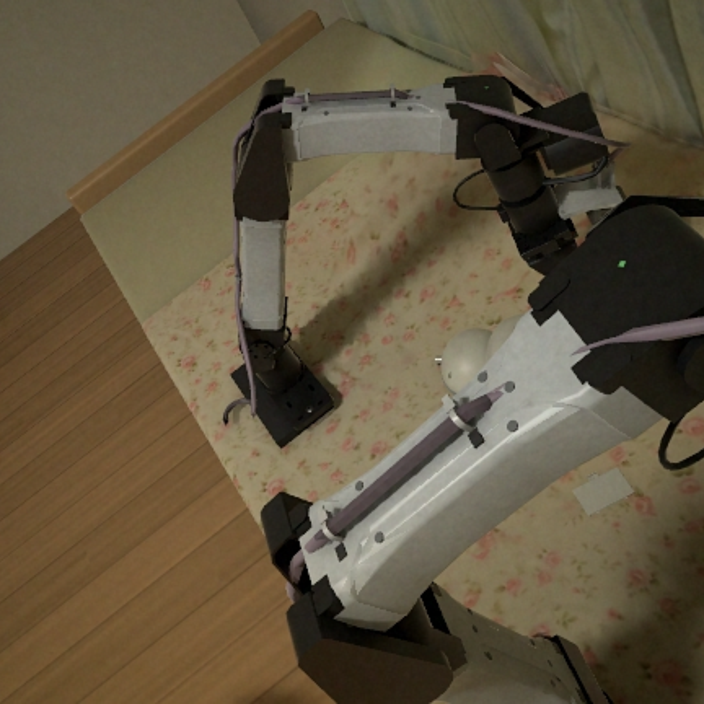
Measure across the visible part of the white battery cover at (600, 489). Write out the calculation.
Physical span: about 5.6 cm
Opposite edges: (578, 501), (624, 477)
Span in pixels = sqrt((624 - 578)^2 + (501 - 477)^2) = 52 px
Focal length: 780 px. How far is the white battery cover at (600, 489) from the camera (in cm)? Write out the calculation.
Distance from the camera = focal length * physical span / span in pixels = 780 * 5.6 / 52 = 84.0 cm
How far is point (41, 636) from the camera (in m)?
1.75
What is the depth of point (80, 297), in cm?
255.9
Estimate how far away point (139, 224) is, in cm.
163.8
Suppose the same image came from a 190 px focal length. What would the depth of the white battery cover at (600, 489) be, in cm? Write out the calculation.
Distance from the camera = focal length * physical span / span in pixels = 190 * 5.6 / 52 = 20.5 cm
